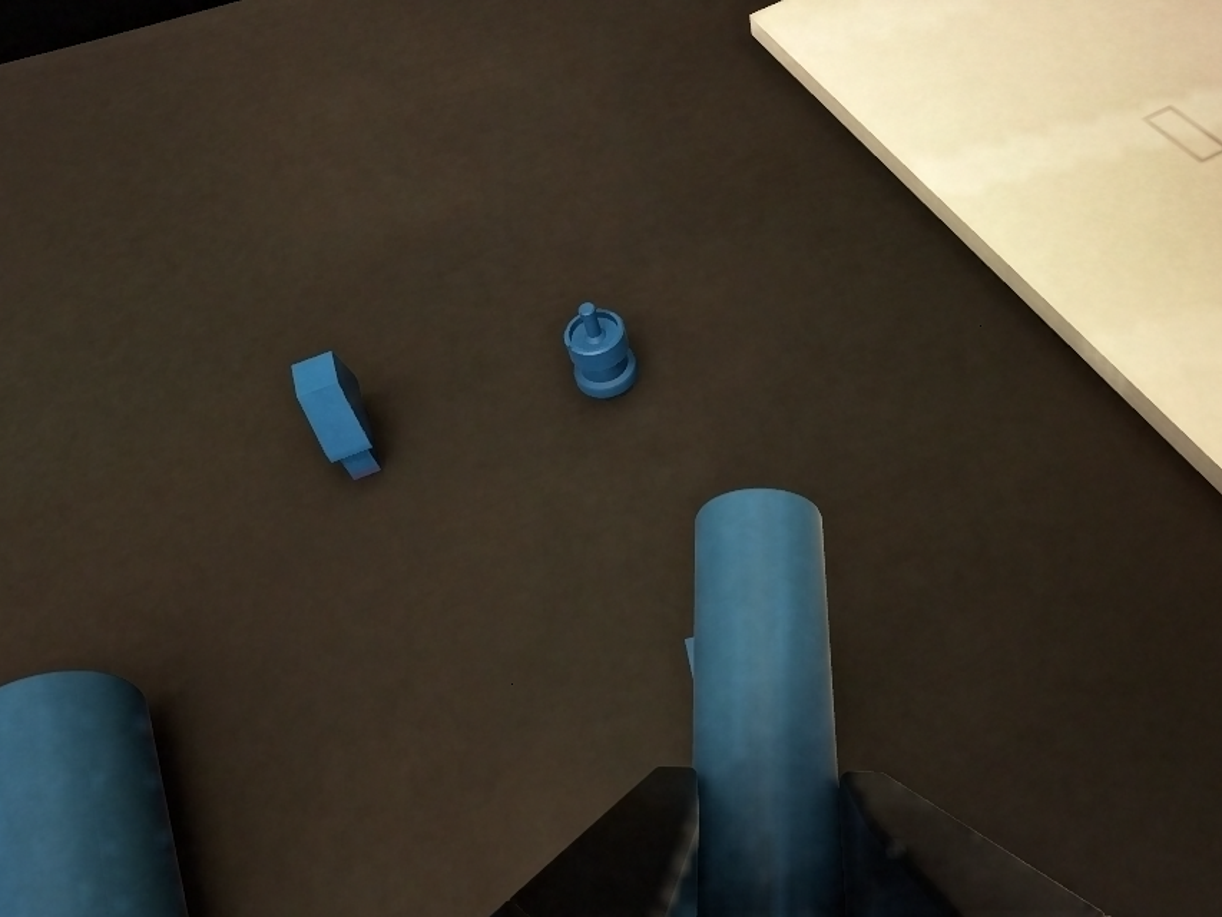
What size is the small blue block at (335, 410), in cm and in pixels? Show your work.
Real size ≈ 2.9 cm
Opposite edges: (315, 356), (360, 476)
Size in the image = √((360 - 315)² + (476 - 356)²) = 128 px
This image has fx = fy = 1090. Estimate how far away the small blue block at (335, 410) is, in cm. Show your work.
Distance = focal length × real size / size in the image = 1090 × 2.9 / 128 = 24.7 cm
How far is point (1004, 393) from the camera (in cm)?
23.2
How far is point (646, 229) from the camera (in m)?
0.280
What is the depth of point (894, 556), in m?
0.213
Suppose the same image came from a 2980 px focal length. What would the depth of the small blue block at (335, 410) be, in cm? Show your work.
Distance = focal length × real size / size in the image = 2980 × 2.9 / 128 = 67.5 cm
